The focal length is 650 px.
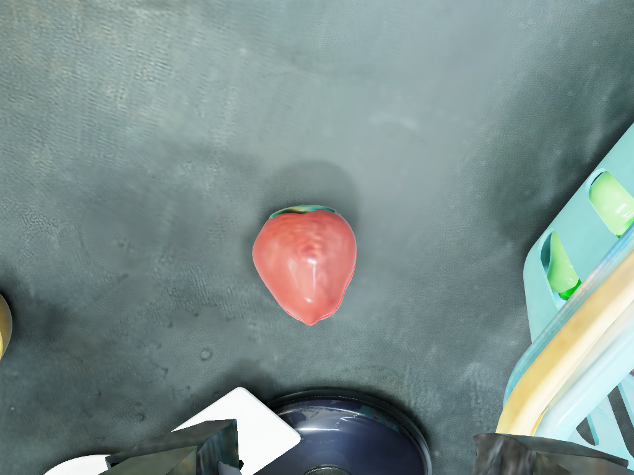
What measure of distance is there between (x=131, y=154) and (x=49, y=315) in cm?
10.0

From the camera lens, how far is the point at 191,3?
26.2 centimetres

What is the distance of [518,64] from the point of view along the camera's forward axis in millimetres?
273

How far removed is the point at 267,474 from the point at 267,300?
0.333 ft

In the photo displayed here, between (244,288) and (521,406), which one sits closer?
(521,406)

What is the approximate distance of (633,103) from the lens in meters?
0.280

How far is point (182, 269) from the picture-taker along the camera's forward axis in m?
0.317

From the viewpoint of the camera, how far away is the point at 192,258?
314 millimetres

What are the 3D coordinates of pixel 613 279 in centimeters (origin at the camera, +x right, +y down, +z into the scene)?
(8.6, 1.2, 18.7)

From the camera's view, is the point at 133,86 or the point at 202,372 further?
the point at 202,372

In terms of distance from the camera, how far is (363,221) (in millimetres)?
305

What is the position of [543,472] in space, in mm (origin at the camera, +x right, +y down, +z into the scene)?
(41, 42, 116)

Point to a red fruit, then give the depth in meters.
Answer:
(301, 239), 0.264 meters

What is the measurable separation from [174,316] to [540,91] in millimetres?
203

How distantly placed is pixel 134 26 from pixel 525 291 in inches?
7.99

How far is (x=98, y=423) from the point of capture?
0.361m

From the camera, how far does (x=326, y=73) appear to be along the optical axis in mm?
274

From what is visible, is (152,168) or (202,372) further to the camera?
(202,372)
